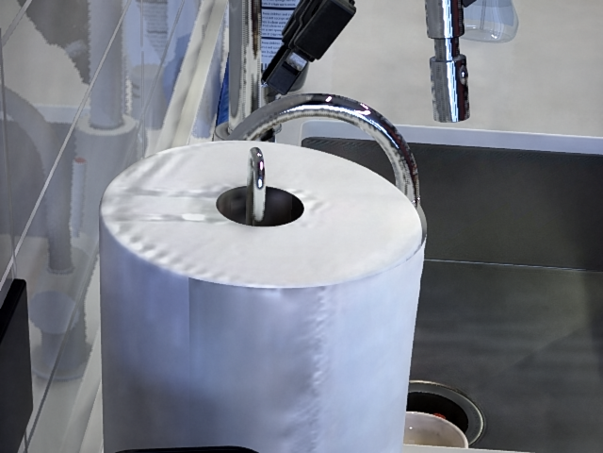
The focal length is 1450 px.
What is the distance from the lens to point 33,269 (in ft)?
2.277

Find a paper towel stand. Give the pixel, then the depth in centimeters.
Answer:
(257, 196), 65.3 centimeters

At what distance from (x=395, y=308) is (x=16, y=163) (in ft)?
0.593

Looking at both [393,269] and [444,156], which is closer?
[393,269]

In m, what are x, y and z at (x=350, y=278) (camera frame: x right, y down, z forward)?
(0.021, 0.022, 0.621)

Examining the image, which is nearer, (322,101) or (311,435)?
(311,435)

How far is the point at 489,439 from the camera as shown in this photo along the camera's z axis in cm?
135.2

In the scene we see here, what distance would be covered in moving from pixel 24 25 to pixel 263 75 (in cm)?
70.5

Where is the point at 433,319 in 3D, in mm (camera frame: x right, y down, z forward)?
(139, 98, 1522)

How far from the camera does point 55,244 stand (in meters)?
0.744

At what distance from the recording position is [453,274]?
1.598 m

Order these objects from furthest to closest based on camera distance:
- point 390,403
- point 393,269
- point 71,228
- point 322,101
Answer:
point 322,101
point 71,228
point 390,403
point 393,269

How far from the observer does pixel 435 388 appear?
1.423 meters

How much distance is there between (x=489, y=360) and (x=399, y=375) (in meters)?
0.805

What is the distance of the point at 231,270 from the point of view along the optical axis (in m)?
0.622

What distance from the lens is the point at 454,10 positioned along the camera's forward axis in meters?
1.032

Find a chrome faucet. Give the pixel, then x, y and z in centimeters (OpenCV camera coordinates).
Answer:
(252, 130), at (-3.5, -6.7, 101.4)

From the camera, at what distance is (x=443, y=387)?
142.6 centimetres

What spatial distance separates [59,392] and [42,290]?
0.084 m
